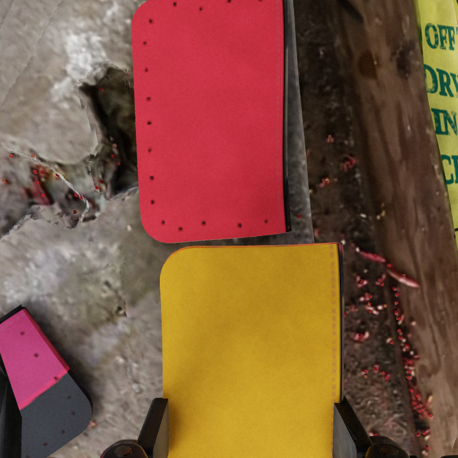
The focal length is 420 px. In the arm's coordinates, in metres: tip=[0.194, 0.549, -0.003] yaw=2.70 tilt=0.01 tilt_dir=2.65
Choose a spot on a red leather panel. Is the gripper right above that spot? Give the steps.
Red leather panel: pixel (199, 85)
Where the gripper would land: (244, 374)
Gap right in the image ≈ -0.021 m
Gap up in the image ≈ 0.140 m
Image right, in the arm's axes = (cos(yaw), sin(yaw)) = (cos(2.70), sin(2.70)) = (-0.904, 0.427)
Image up, in the arm's axes = (-sin(yaw), cos(yaw)) = (-0.427, -0.904)
Move = gap right × image right + gap up × image up = -0.021 × (-0.904, 0.427) + 0.140 × (-0.427, -0.904) = (-0.041, -0.136) m
Goal = tip + move = (0.194, 0.549) + (-0.041, -0.136) = (0.153, 0.413) m
Length of the move = √((-0.041)² + (-0.136)²) = 0.142 m
Lined up (within 0.02 m)? 0.142 ≥ 0.02, so no
